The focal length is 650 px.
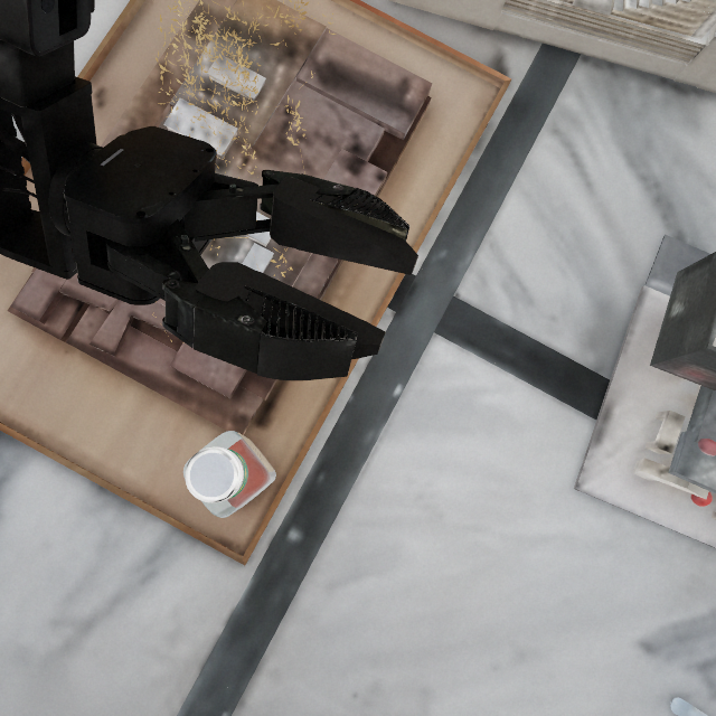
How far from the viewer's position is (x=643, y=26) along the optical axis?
722 mm

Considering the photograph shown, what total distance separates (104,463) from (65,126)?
1.416 feet

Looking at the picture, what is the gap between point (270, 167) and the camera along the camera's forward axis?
2.282 ft

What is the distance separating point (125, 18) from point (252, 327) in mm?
630

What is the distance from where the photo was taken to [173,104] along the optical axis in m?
0.697

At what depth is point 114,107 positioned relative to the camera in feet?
2.400

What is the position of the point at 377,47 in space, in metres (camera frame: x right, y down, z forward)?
(0.023, -0.364, 0.766)

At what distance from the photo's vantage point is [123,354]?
671 mm

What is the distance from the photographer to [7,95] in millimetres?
290

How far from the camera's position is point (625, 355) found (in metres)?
0.724

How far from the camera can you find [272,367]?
0.289 metres

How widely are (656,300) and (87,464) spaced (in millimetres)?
641

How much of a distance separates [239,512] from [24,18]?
503 mm

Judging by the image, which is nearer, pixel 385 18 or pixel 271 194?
pixel 271 194

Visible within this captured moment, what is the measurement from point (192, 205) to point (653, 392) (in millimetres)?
575

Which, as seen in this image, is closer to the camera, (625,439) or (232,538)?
(232,538)

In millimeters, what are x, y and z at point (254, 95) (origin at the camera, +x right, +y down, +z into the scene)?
(-110, -279, 694)

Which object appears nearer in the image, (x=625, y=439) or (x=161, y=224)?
(x=161, y=224)

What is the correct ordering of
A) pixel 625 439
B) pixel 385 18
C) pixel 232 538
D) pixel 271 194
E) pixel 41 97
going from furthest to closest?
pixel 385 18, pixel 625 439, pixel 232 538, pixel 271 194, pixel 41 97

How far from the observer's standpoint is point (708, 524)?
0.699m

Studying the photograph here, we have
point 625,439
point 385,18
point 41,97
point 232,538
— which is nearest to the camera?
point 41,97

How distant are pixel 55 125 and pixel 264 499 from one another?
0.447 meters

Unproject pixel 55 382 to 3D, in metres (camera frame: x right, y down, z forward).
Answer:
(-0.314, 0.025, 0.678)
